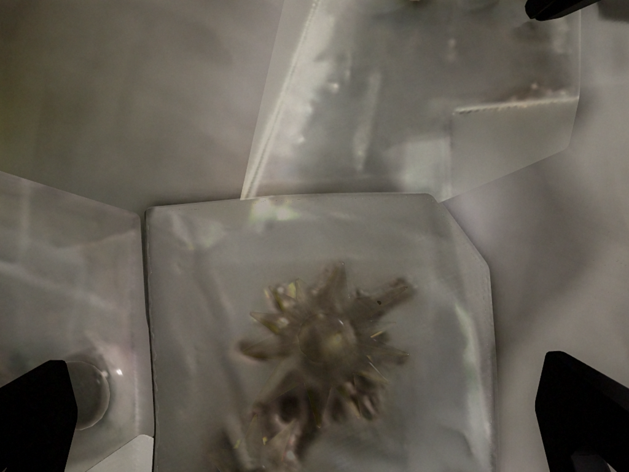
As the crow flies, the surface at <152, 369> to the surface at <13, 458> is 4.0 cm.
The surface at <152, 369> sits 13.4 cm from the camera.
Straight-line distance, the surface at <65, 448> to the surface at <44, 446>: 0.9 cm.
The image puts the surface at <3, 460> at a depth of 9.3 cm.
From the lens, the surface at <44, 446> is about 10.7 cm away.
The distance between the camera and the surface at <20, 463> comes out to 10.6 cm.
